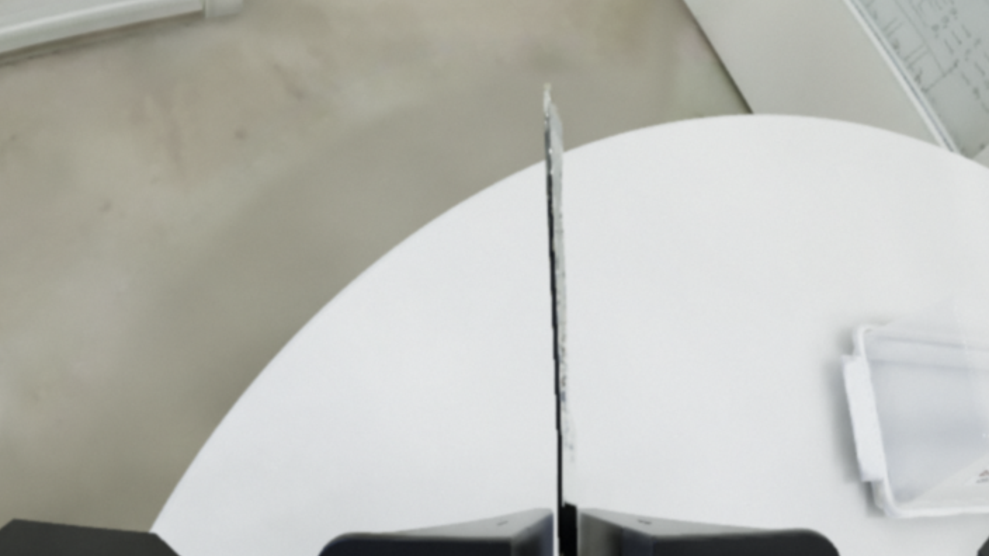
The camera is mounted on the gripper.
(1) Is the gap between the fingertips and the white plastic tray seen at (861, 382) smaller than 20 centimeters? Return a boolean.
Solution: False
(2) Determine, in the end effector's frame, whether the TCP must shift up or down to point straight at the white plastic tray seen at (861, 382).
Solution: Down
